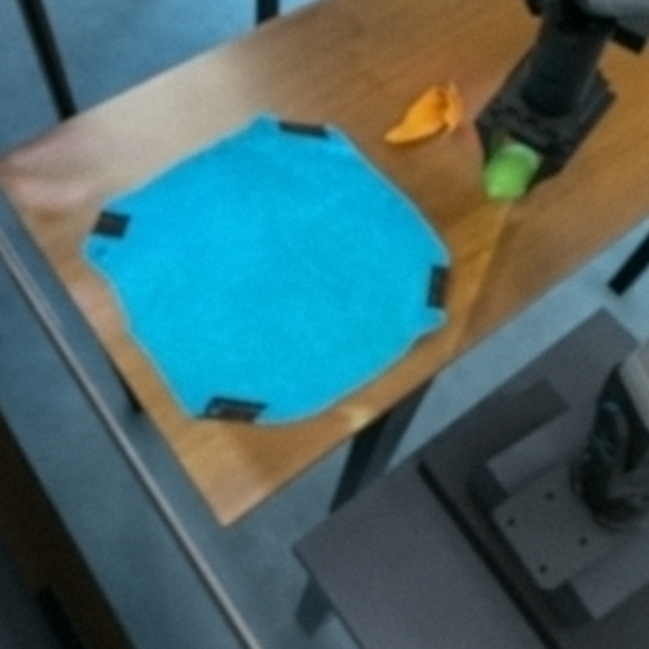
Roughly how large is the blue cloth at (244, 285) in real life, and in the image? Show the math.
Actual span ≈ 31.5 cm
Opposite edges: (143, 349), (398, 191)
Apparent span = √((398 - 143)² + (349 - 191)²) = 300 px
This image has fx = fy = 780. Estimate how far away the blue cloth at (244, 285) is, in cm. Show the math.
Depth = focal length × actual span / apparent span = 780 × 31.5 / 300 = 81.9 cm
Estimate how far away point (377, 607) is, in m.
0.715
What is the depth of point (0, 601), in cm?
69.6
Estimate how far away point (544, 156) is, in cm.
70.5
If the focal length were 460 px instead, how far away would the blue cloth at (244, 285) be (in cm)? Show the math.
Depth = focal length × actual span / apparent span = 460 × 31.5 / 300 = 48.3 cm
